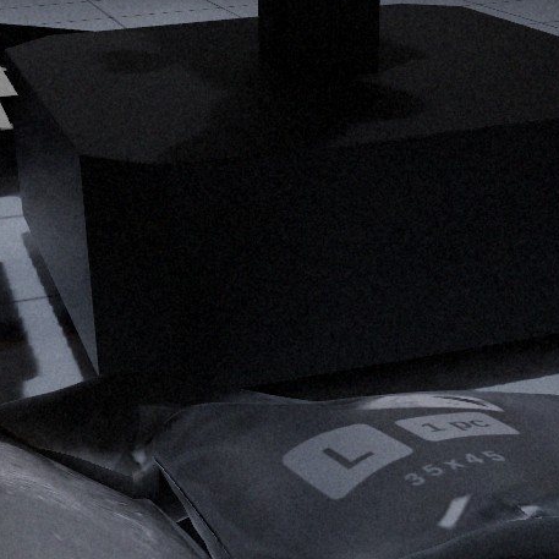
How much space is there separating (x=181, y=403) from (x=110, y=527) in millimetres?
151

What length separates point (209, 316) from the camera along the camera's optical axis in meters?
0.967

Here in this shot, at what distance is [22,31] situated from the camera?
6.461ft

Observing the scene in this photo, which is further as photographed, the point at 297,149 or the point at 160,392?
the point at 297,149

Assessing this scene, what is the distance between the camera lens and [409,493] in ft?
2.336

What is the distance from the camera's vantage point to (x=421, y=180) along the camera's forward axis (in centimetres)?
99.0

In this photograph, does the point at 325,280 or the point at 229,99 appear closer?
the point at 325,280

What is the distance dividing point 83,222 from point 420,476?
0.397 meters

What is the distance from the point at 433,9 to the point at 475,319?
61.1cm

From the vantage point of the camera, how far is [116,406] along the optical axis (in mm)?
820

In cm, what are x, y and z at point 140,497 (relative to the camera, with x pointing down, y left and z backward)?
(14.9, 9.5, -77.1)

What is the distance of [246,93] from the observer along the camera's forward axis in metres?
1.125

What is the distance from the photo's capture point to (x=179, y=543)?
71.8 cm

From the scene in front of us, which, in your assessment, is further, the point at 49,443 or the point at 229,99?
the point at 229,99

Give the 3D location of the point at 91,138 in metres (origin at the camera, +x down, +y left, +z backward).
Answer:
(-0.121, 0.162, -0.986)

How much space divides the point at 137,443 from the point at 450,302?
375 millimetres

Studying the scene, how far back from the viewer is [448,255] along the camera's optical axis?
1027mm

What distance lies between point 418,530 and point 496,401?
7.18 inches

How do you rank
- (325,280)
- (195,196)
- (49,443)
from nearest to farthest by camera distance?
1. (49,443)
2. (195,196)
3. (325,280)

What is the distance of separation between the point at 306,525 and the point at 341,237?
0.343 metres

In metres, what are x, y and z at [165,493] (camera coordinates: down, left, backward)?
(0.149, 0.079, -0.785)

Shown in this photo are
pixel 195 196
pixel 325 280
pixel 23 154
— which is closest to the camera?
pixel 195 196

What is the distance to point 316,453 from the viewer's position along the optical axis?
2.445 ft
